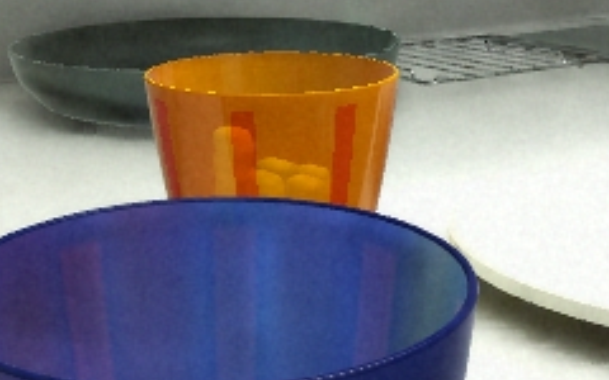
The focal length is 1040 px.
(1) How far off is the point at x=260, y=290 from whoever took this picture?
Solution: 19.1 centimetres
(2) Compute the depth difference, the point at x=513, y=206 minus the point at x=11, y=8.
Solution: -34.0 centimetres
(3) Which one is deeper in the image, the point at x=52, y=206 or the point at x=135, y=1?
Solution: the point at x=135, y=1
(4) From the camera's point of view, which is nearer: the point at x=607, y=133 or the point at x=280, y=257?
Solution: the point at x=280, y=257
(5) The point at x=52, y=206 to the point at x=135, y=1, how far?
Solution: 38.0 centimetres
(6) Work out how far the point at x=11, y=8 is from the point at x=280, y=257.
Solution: 61.8 centimetres
